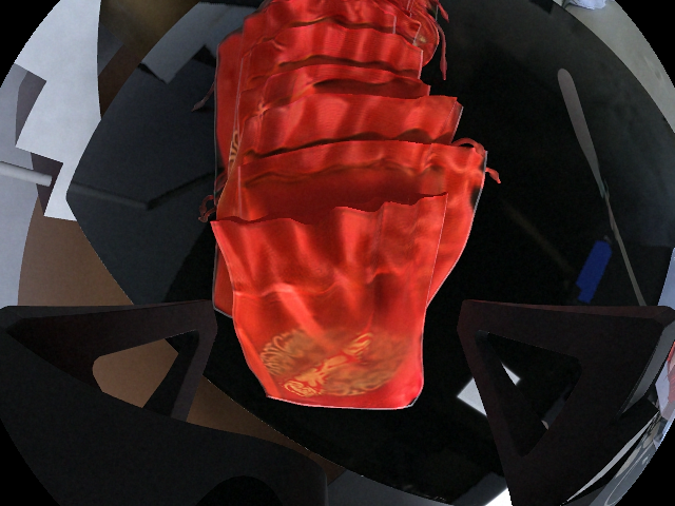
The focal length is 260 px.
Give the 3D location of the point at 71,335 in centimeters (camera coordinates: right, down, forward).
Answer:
(-5.2, 1.6, 2.9)

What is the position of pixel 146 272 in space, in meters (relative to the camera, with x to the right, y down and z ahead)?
(-0.155, 0.016, 0.169)

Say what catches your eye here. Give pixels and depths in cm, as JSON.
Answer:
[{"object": "red drawstring pouch", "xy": [315, 290], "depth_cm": 10.0}]

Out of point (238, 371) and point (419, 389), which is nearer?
point (419, 389)

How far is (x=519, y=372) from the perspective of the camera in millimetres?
141

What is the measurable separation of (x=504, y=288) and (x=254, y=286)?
0.493ft

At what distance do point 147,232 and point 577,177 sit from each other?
35.4 centimetres

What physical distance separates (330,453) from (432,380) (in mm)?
94

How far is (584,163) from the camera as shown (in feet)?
0.46

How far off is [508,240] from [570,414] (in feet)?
0.45

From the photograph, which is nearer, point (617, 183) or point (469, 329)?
point (469, 329)

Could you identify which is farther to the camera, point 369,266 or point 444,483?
point 444,483

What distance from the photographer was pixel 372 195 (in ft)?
0.33

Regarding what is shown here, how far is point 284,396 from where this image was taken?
0.498 ft

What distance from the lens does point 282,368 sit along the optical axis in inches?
5.15

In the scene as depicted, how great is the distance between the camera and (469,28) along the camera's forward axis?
5.96 inches

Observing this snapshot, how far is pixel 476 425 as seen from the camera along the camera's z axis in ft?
0.47

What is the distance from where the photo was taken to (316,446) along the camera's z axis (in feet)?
0.50
